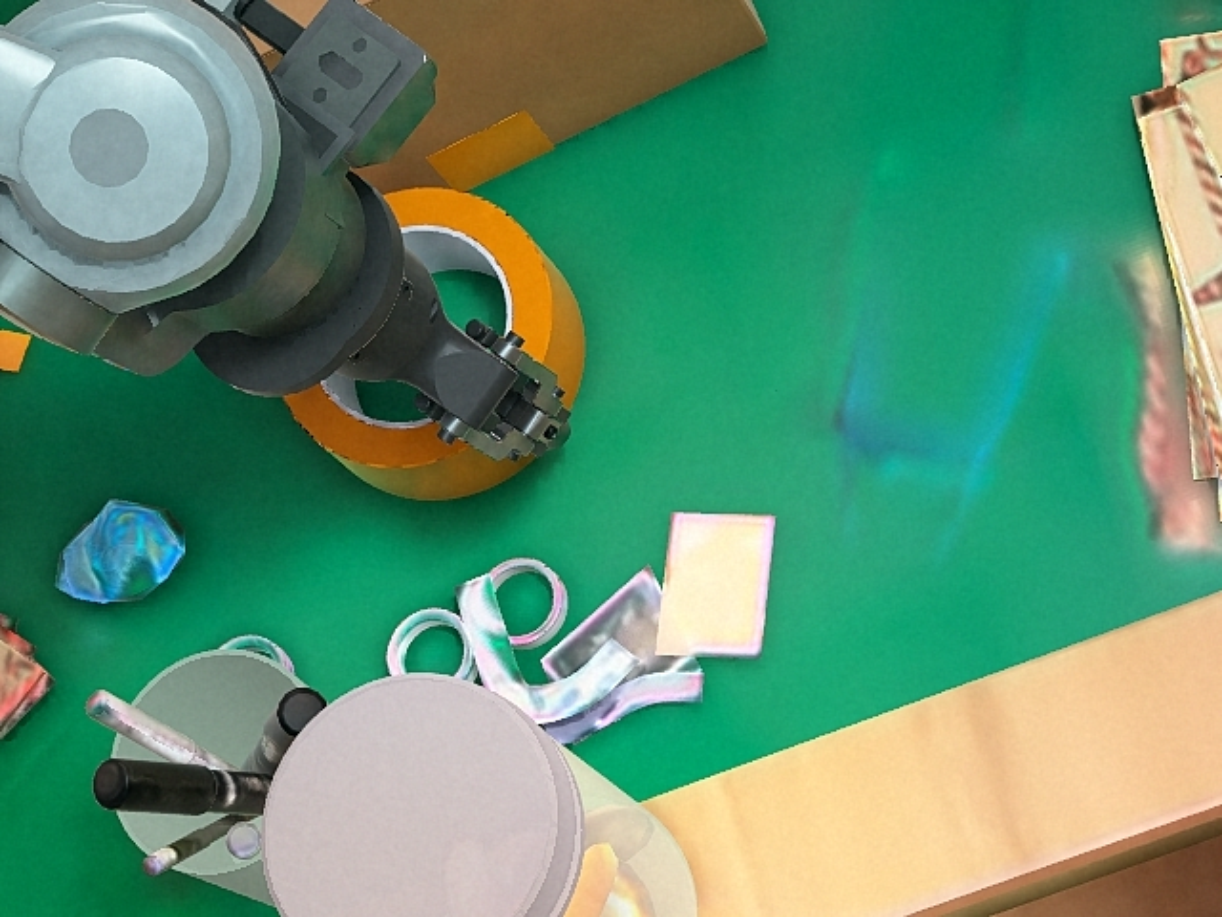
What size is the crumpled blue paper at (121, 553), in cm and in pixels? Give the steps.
Physical size ≈ 4.8 cm
Edges: (78, 597), (165, 510)
Apparent size = √((165 - 78)² + (597 - 510)²) = 123 px
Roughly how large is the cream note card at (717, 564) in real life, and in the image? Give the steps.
Physical size ≈ 5.4 cm
Edges: (708, 656), (723, 513)
Apparent size = √((723 - 708)² + (656 - 513)²) = 144 px
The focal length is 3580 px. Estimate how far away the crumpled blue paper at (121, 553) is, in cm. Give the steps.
Depth = focal length · physical size / apparent size = 3580 · 4.8 / 123 = 139.7 cm
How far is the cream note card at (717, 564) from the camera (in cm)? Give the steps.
Depth = focal length · physical size / apparent size = 3580 · 5.4 / 144 = 134.2 cm
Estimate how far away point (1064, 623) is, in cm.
127.4
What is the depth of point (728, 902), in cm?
108.6
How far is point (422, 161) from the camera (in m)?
1.365
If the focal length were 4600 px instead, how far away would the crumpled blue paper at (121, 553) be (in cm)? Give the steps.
Depth = focal length · physical size / apparent size = 4600 · 4.8 / 123 = 179.5 cm
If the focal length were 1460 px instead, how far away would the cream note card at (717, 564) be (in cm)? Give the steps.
Depth = focal length · physical size / apparent size = 1460 · 5.4 / 144 = 54.8 cm
